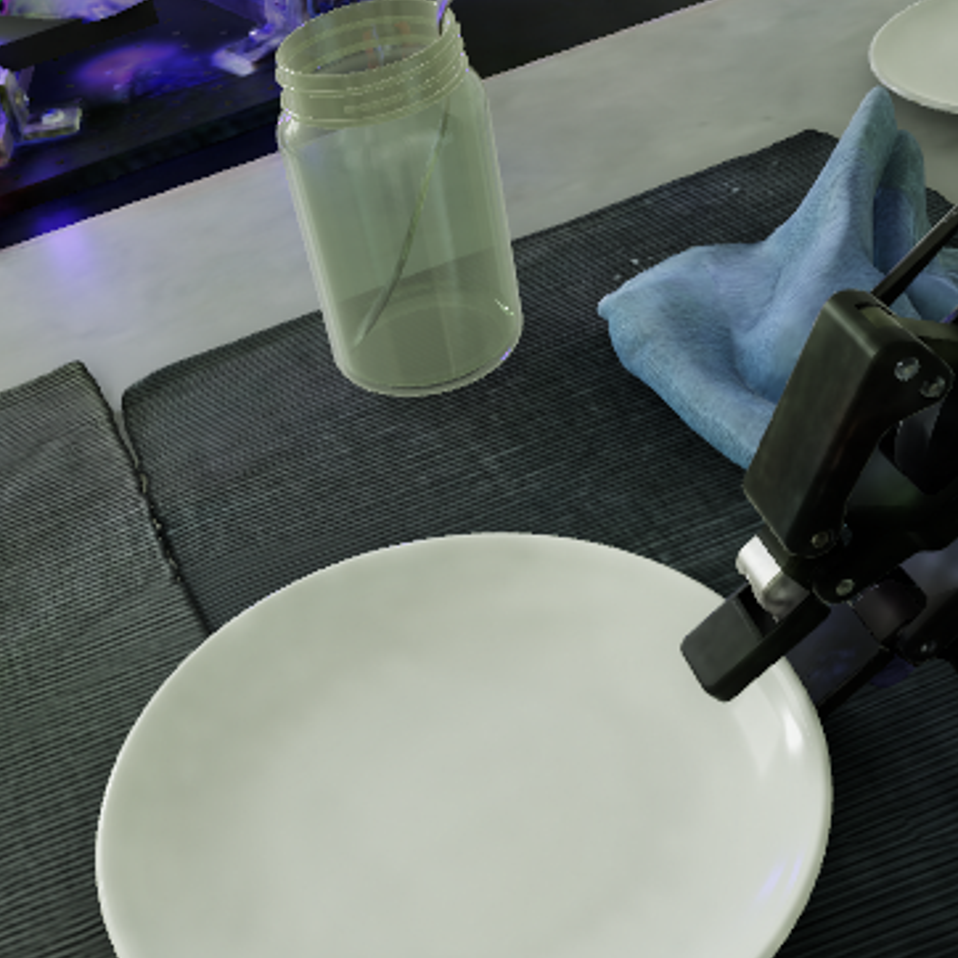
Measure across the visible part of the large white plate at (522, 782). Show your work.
Real size ≈ 19.5 cm
Edge pixels: (111, 942), (814, 707)
Apparent size = √((814 - 111)² + (942 - 707)²) = 741 px
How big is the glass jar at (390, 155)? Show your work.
Real size ≈ 14.5 cm
Edge pixels: (353, 5), (449, 390)
Apparent size = √((449 - 353)² + (390 - 5)²) = 397 px
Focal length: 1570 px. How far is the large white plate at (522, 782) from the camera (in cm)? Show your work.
Depth = focal length · real size / apparent size = 1570 · 19.5 / 741 = 41.3 cm
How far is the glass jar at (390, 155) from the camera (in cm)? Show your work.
Depth = focal length · real size / apparent size = 1570 · 14.5 / 397 = 57.3 cm
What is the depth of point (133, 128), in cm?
88.3
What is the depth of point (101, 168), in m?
0.863
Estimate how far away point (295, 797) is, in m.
0.453
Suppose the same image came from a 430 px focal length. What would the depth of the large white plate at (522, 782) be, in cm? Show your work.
Depth = focal length · real size / apparent size = 430 · 19.5 / 741 = 11.3 cm
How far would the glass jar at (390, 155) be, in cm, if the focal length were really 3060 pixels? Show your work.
Depth = focal length · real size / apparent size = 3060 · 14.5 / 397 = 111.8 cm
